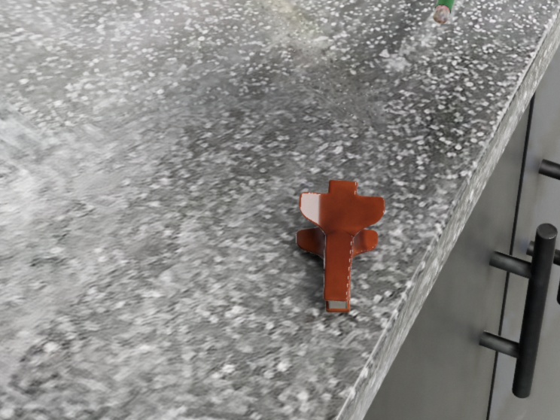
The 3D distance between the pencil near (442, 9) and point (443, 229) comes to 0.102 meters.
The pencil near (442, 9) sits 0.874 meters from the camera.
Measured point to point, point (29, 77) and point (160, 270) are 0.141 meters apart.
